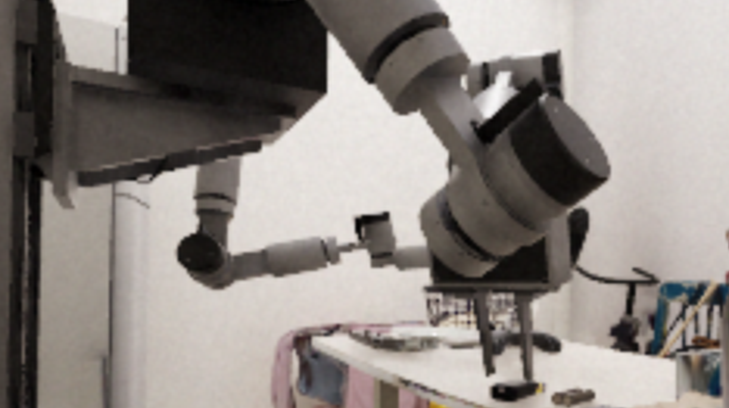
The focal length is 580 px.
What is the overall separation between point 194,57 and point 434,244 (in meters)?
0.376

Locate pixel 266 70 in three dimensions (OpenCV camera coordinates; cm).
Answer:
(-8.2, -13.0, 66.7)

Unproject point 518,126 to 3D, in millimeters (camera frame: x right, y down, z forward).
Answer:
(91, -44, 326)

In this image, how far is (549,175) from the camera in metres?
0.310

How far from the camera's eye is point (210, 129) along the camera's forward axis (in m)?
0.721

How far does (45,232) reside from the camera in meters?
1.903

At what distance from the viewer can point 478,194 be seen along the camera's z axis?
336mm

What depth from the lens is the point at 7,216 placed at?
650 mm

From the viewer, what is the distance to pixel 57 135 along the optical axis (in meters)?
0.672

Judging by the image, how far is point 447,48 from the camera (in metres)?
0.358

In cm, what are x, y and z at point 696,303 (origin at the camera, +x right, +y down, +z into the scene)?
(86.0, 25.2, 130.5)

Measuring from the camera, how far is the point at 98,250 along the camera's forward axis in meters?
1.931

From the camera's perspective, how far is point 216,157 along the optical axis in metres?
0.837

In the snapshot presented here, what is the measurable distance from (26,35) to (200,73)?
0.483 ft
